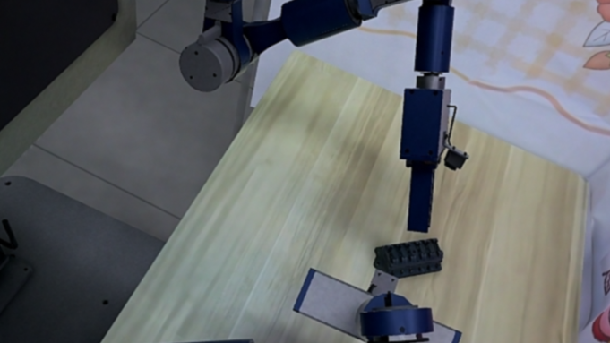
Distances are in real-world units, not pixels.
Calculate the distance from the spot at pixel (167, 34) to the spot at pixel (133, 317). Tell me briefly. Answer: Straight line: 62.0 in.
Is the spot at pixel (296, 76) or is the spot at pixel (167, 34) the farther one from the camera? Tell me briefly. Answer: Farther: the spot at pixel (167, 34)
What's the as-the-crow-flies distance from the spot at pixel (159, 81) to the spot at pixel (296, 76)? Tell me briefly. Answer: roughly 41.3 in
how far apart the spot at pixel (98, 226) and the spot at pixel (551, 170)
Tell me briefly. Answer: Around 35.7 in.
How far is the spot at pixel (98, 226) from where the picture was taken? Answer in a sentence. Answer: It's roughly 46.3 in from the lens.
Would you say the spot at pixel (159, 81) lies more than 100 in from where the camera is? Reply YES or NO. Answer: NO
